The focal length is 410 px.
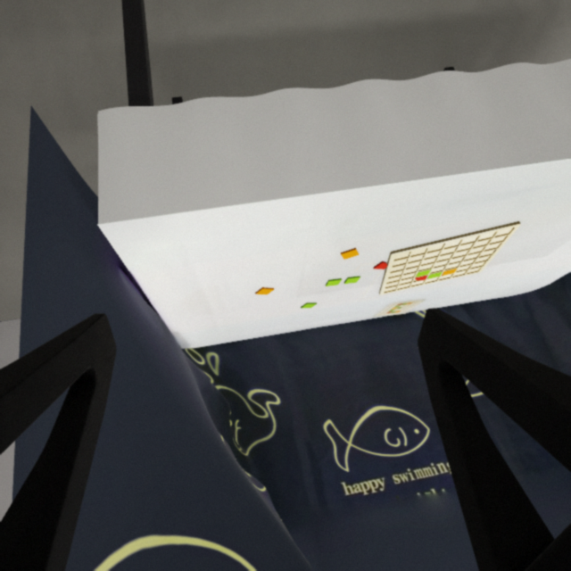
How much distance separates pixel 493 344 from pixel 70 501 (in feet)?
0.333

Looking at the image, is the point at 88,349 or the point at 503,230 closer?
the point at 88,349

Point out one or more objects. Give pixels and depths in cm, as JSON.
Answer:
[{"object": "pattern card", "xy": [395, 305], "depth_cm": 100.5}, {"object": "wooden grid board", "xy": [444, 255], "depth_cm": 73.9}]

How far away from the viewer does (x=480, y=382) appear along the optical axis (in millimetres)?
89

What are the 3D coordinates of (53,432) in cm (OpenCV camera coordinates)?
(-5.5, 3.5, 9.7)

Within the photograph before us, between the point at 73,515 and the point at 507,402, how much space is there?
9.8 cm

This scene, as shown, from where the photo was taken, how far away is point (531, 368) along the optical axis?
0.260 ft

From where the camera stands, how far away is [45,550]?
84mm

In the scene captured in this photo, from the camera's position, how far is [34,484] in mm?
91

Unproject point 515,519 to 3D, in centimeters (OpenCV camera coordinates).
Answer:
(5.1, 5.2, 9.1)

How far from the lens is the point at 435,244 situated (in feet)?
2.232

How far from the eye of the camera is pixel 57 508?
0.291 ft

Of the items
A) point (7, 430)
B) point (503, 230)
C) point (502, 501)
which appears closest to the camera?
point (7, 430)

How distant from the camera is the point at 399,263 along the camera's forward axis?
74.0 cm

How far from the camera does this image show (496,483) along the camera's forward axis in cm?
9.5

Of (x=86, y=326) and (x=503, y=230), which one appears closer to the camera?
(x=86, y=326)

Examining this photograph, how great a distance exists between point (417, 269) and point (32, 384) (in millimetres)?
769

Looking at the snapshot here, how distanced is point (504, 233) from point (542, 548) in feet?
2.321
